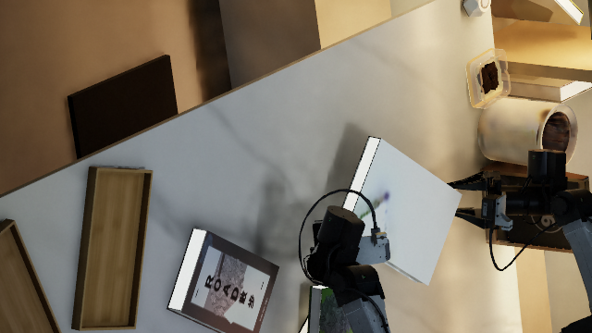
### how long the wooden tray at column 102, row 246 in real life
(in feet) Digits only.
0.9

### Where along the depth axis is the translucent ashtray at column 489, row 88, counting from the camera, in feet? Digits only.
15.7

### The translucent ashtray at column 489, row 88 and the wooden tray at column 102, row 246: distance, in feet? Digits only.
3.6

